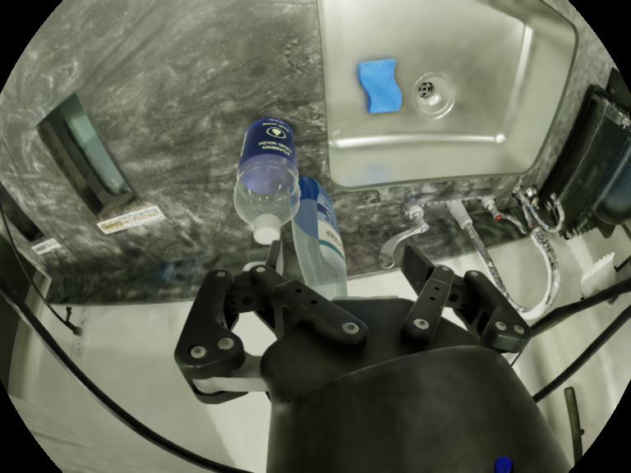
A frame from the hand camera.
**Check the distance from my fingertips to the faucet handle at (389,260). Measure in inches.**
11 in

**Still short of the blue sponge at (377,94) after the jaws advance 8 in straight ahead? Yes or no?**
yes

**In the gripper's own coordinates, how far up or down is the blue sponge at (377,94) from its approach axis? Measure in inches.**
7 in up

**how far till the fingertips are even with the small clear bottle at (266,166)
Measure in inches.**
2 in

